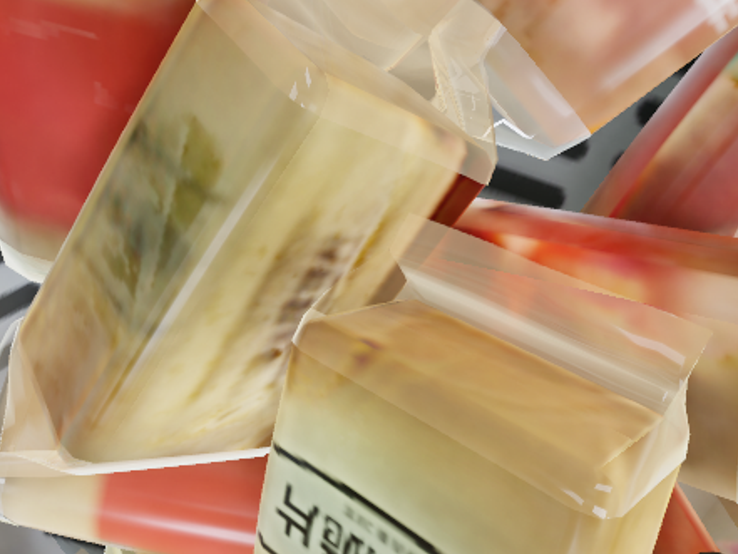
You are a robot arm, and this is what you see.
The camera depth at the spot at pixel (604, 149) is sixteen centimetres.
The wrapped yellow snack at pixel (295, 189) and the spot at pixel (102, 419) sit about four centimetres from each other.
The spot at pixel (320, 270) and the spot at pixel (604, 149) are eight centimetres apart.
When the spot at pixel (102, 419) and the spot at pixel (650, 101) are compared by distance to the camera, the closer is the spot at pixel (102, 419).
